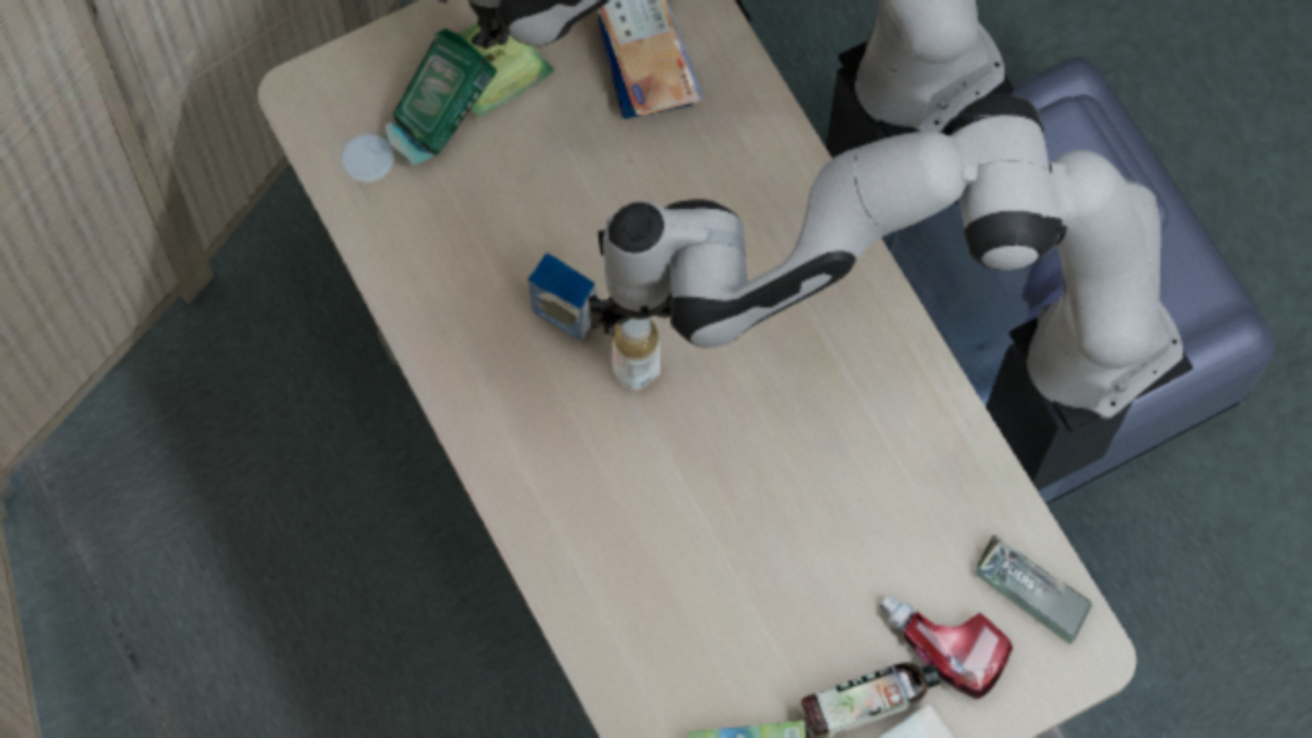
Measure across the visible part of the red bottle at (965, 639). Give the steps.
Actual span ~ 9.9 cm
Endpoints: (937, 668), (987, 617)
Apparent span = sqrt((987 - 937)**2 + (668 - 617)**2) = 71 px
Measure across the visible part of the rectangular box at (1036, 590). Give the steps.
Actual span ~ 16.5 cm
Endpoints: (984, 551), (1082, 624)
Apparent span = sqrt((1082 - 984)**2 + (624 - 551)**2) = 122 px
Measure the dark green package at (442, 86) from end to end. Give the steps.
Actual span ~ 18.7 cm
Endpoints: (397, 150), (471, 47)
Apparent span = sqrt((471 - 397)**2 + (150 - 47)**2) = 127 px
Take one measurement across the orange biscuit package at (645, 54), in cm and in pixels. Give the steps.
Actual span ~ 10.0 cm
Endpoints: (619, 64), (682, 41)
Apparent span = sqrt((682 - 619)**2 + (64 - 41)**2) = 67 px
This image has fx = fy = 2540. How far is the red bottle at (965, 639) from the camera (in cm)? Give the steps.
Distance from the camera = focal length * actual span / apparent span = 2540 * 9.9 / 71 = 354.2 cm
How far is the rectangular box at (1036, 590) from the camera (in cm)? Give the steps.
Distance from the camera = focal length * actual span / apparent span = 2540 * 16.5 / 122 = 343.5 cm
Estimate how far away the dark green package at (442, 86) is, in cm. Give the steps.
Distance from the camera = focal length * actual span / apparent span = 2540 * 18.7 / 127 = 374.0 cm
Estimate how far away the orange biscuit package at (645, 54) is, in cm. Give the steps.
Distance from the camera = focal length * actual span / apparent span = 2540 * 10.0 / 67 = 379.1 cm
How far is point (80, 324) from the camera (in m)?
4.167
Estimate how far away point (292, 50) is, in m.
4.235
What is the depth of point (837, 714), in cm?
339.4
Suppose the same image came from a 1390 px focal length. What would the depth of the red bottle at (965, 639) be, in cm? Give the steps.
Distance from the camera = focal length * actual span / apparent span = 1390 * 9.9 / 71 = 193.8 cm
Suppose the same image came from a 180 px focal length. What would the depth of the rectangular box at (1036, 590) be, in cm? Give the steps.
Distance from the camera = focal length * actual span / apparent span = 180 * 16.5 / 122 = 24.3 cm
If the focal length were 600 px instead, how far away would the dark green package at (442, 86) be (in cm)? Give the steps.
Distance from the camera = focal length * actual span / apparent span = 600 * 18.7 / 127 = 88.3 cm
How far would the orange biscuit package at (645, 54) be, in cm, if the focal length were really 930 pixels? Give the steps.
Distance from the camera = focal length * actual span / apparent span = 930 * 10.0 / 67 = 138.8 cm
